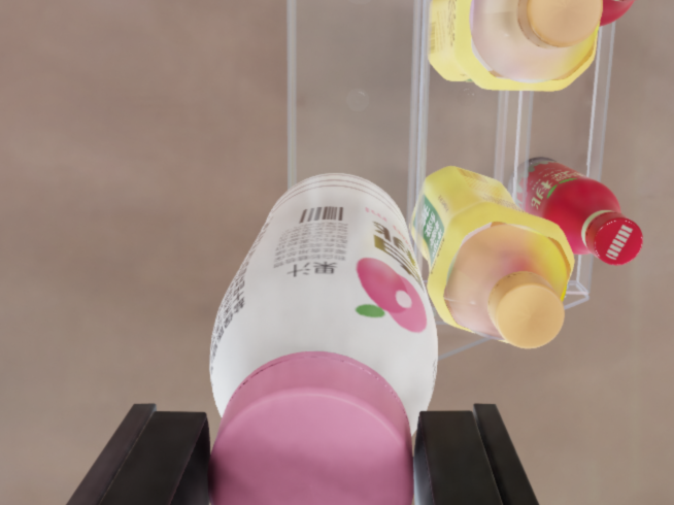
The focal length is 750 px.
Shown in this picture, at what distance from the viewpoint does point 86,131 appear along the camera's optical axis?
589 millimetres

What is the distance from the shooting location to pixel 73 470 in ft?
2.170

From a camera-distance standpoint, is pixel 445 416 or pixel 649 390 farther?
pixel 649 390

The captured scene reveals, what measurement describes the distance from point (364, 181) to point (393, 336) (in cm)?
14.0

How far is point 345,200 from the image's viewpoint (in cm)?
25.1

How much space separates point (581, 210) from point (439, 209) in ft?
0.282

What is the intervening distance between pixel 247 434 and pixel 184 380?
1.710 feet

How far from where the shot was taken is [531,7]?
274 mm

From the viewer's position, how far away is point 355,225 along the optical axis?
21.6cm

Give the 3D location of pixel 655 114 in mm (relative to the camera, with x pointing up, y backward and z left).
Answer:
(107, -576, -248)

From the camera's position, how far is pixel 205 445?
14.0 centimetres

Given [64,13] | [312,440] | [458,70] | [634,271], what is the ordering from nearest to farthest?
[312,440] → [458,70] → [64,13] → [634,271]

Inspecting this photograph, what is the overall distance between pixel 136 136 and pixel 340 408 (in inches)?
19.55

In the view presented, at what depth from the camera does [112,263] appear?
0.615 metres

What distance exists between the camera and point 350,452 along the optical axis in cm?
13.6

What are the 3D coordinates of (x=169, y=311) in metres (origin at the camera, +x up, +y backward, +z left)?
(-0.049, -0.624, 0.138)

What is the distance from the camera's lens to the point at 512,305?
0.992 feet

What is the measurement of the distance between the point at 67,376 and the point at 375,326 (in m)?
0.536

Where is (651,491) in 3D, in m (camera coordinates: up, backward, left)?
(-0.209, -0.655, -0.276)

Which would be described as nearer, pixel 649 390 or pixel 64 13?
pixel 64 13

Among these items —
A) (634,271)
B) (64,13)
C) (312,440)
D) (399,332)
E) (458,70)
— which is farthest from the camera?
(634,271)

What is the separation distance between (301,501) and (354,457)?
0.52 inches

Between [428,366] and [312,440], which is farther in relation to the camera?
[428,366]
